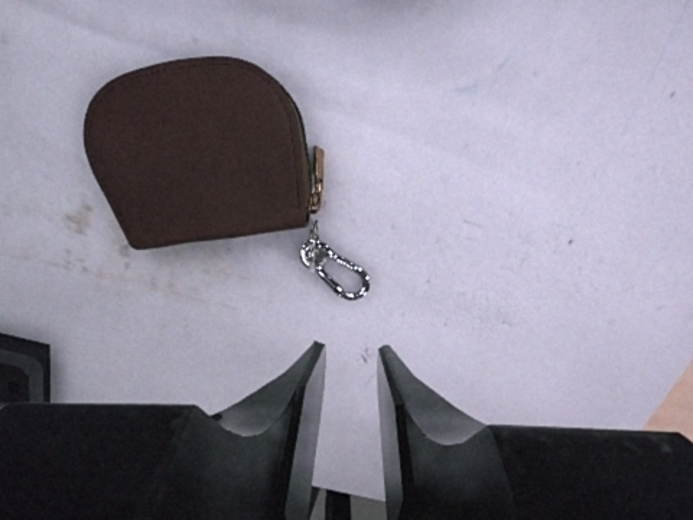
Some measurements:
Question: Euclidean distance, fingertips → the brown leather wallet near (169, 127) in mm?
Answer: Approximately 134 millimetres.

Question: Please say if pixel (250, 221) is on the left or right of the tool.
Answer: My answer: left.

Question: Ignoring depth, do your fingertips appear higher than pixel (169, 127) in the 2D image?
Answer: No.

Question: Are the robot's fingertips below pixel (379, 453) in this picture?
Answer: No.

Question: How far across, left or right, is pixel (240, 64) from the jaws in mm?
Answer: About 53 millimetres to the left, I think.

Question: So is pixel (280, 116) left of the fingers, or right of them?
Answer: Left, I think.

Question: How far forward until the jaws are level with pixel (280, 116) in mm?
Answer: Roughly 85 millimetres.

